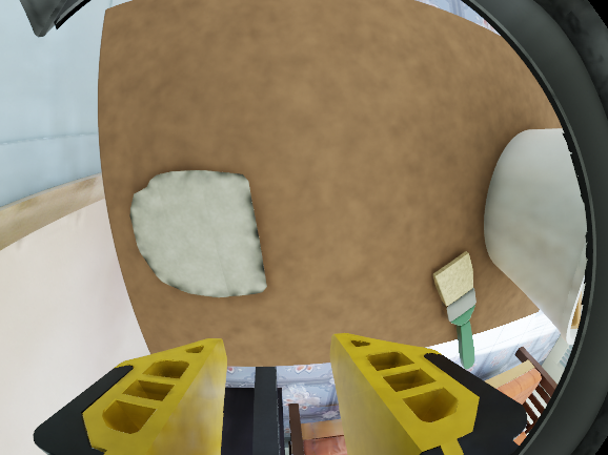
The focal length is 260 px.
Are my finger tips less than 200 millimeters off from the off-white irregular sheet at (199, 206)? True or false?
True
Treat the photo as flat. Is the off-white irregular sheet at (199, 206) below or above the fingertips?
Above
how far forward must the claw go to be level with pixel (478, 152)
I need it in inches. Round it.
~5 inches
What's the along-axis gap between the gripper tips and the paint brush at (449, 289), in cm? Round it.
~11 centimeters
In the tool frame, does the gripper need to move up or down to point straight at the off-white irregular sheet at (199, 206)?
Up
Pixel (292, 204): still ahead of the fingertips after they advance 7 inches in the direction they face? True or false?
False
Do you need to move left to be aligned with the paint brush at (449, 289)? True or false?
False
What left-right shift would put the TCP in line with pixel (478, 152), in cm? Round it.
Right 18 centimeters
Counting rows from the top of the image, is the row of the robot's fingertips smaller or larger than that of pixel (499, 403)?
Smaller
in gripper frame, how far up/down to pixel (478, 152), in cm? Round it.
Up 7 centimeters
